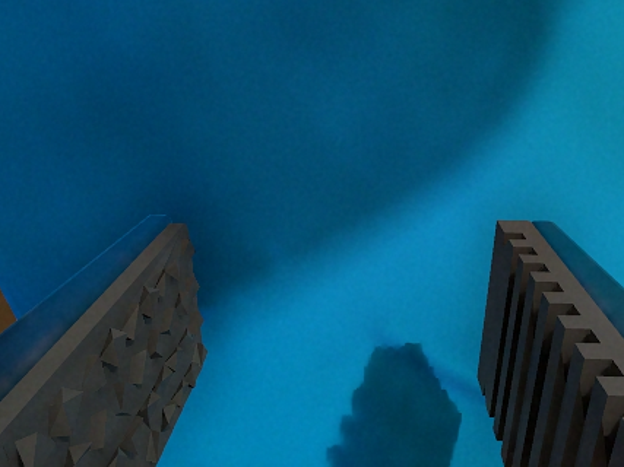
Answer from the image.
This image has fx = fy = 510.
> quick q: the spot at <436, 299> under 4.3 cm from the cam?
no
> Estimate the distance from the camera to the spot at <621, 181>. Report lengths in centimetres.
9.4
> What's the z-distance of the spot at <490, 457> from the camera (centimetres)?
8.2
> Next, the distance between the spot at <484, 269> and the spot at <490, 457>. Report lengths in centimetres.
3.1
